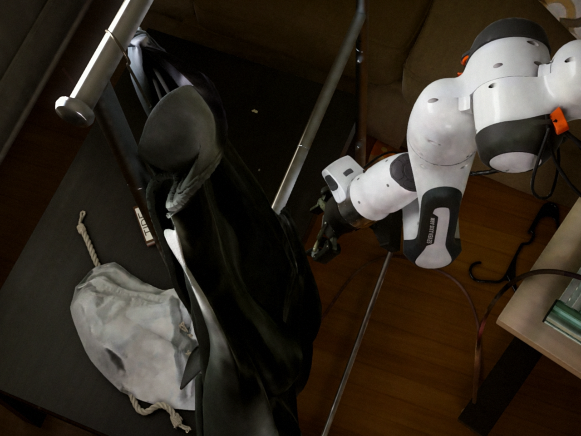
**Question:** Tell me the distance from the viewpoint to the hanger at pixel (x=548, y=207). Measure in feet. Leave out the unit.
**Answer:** 8.4

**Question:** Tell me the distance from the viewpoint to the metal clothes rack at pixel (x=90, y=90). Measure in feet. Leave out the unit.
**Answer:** 2.7

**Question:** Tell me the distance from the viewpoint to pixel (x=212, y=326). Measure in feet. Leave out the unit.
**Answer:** 2.9

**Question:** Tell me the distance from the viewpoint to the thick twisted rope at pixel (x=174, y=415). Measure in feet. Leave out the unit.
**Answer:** 6.2

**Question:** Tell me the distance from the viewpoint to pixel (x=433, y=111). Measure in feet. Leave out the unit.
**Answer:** 4.5

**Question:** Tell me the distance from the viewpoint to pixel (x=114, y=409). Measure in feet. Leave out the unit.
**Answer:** 6.3

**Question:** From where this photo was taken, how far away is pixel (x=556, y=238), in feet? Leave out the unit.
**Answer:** 5.6

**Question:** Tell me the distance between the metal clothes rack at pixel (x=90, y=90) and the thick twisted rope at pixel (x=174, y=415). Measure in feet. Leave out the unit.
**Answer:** 3.9

